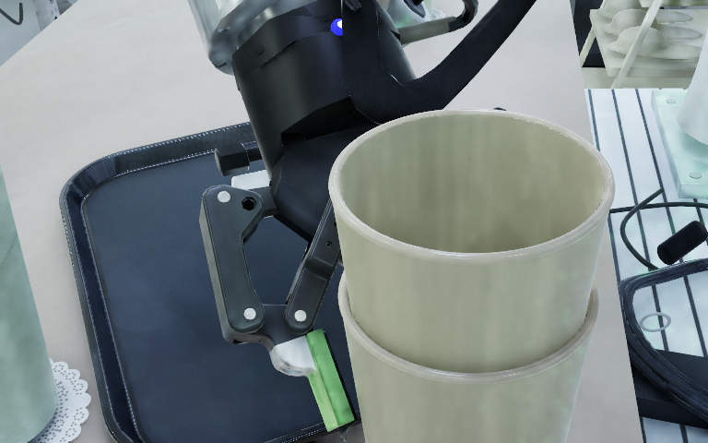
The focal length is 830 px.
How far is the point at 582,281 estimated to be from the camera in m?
0.250

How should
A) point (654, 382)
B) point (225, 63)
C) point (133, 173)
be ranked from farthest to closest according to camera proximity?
point (133, 173)
point (654, 382)
point (225, 63)

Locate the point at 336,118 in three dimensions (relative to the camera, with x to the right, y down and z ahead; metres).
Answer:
(-0.007, -0.041, 0.331)

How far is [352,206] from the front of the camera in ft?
0.932

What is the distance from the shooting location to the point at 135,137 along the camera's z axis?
0.732 m

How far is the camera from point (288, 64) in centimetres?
33.3

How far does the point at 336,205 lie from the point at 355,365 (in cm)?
6.5

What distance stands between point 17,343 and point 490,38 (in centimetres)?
27.3

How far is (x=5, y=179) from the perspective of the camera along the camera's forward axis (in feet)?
2.249

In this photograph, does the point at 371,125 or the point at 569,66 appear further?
the point at 569,66

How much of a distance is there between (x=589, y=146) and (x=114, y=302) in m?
0.364

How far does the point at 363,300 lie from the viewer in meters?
0.262

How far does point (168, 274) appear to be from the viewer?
56.1cm

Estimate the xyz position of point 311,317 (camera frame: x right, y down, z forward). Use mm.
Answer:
(-16, 37, 316)

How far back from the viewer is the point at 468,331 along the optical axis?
0.244 metres

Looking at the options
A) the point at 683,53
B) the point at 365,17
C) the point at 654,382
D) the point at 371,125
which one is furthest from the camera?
the point at 683,53

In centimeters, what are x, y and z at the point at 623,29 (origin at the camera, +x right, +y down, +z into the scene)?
(66.7, -47.6, 205.8)

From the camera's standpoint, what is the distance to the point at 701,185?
0.862m

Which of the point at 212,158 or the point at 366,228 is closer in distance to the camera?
the point at 366,228

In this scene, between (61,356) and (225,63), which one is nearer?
(225,63)

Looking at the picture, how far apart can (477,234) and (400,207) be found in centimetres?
3.4

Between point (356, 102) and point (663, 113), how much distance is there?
77.4 centimetres

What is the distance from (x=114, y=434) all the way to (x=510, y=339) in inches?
10.24
